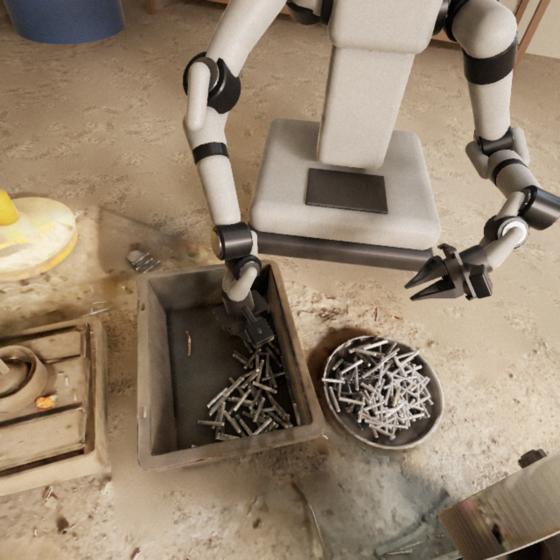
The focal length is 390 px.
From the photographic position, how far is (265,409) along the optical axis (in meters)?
0.801

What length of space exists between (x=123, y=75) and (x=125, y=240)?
1.090 meters

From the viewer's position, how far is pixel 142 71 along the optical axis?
5.982 ft

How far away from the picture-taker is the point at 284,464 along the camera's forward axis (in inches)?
29.70

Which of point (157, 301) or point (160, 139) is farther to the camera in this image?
point (160, 139)

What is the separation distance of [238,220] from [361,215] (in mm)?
358

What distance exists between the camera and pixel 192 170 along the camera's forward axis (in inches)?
53.10

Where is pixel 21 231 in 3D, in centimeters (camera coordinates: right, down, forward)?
(-66.8, -12.6, 101.2)

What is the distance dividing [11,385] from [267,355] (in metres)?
0.487

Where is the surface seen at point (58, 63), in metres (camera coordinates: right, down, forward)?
(-1.034, -1.010, 1.825)

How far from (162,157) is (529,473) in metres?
1.362

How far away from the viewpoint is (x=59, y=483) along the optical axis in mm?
711

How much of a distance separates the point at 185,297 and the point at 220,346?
146 millimetres

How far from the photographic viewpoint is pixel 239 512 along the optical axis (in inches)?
27.48

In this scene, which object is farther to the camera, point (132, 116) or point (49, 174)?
point (132, 116)

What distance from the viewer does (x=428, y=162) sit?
1.468 meters

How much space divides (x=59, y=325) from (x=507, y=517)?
0.838m

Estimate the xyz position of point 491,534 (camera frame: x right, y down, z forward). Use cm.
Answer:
(19.1, 23.0, 35.5)

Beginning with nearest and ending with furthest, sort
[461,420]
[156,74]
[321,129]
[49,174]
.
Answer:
[461,420], [321,129], [49,174], [156,74]

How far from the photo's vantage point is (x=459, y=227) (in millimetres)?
1235

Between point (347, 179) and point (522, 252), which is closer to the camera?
point (347, 179)

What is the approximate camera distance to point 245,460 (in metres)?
0.754

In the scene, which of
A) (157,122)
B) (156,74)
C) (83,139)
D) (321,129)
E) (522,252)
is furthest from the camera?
(156,74)
